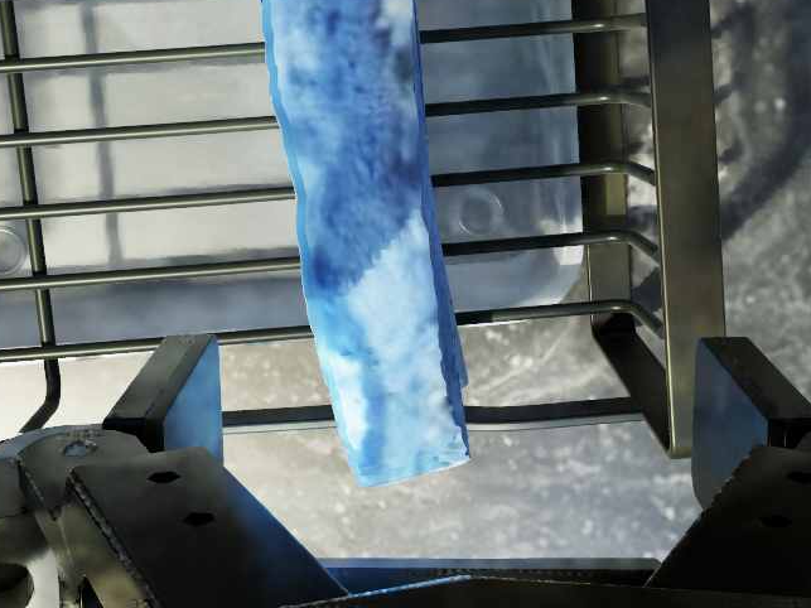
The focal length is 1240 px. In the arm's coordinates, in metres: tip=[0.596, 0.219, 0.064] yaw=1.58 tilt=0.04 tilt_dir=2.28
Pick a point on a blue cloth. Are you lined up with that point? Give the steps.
Blue cloth: at (400, 300)
Spot straight below the gripper: (444, 319)
Gap right in the picture ≈ -0.008 m
Gap up in the picture ≈ 0.007 m
Picture right, in the arm's axes = (cos(yaw), sin(yaw)) = (cos(1.58), sin(1.58)) = (-0.009, 1.000)
Picture up, in the arm's axes = (-sin(yaw), cos(yaw)) = (-1.000, -0.009)
Move = gap right × picture right + gap up × picture up = -0.008 × (-0.009, 1.000) + 0.007 × (-1.000, -0.009) = (-0.007, -0.008) m
Goal = tip + move = (0.596, 0.219) + (-0.007, -0.008) = (0.589, 0.211) m
Distance to move = √((-0.007)² + (-0.008)²) = 0.011 m
Lined up (within 0.02 m)? 0.011 < 0.02, so yes
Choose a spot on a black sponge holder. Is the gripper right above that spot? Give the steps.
Black sponge holder: at (685, 38)
Spot straight below the gripper: (444, 319)
Gap right in the picture ≈ 0.039 m
Gap up in the picture ≈ 0.050 m
Picture right, in the arm's axes = (cos(yaw), sin(yaw)) = (cos(1.58), sin(1.58)) = (-0.009, 1.000)
Picture up, in the arm's axes = (-sin(yaw), cos(yaw)) = (-1.000, -0.009)
Move = gap right × picture right + gap up × picture up = 0.039 × (-0.009, 1.000) + 0.050 × (-1.000, -0.009) = (-0.050, 0.039) m
Goal = tip + move = (0.596, 0.219) + (-0.050, 0.039) = (0.546, 0.258) m
Distance to move = √((-0.050)² + 0.039²) = 0.063 m
Lined up (within 0.02 m)? 0.063 ≥ 0.02, so no
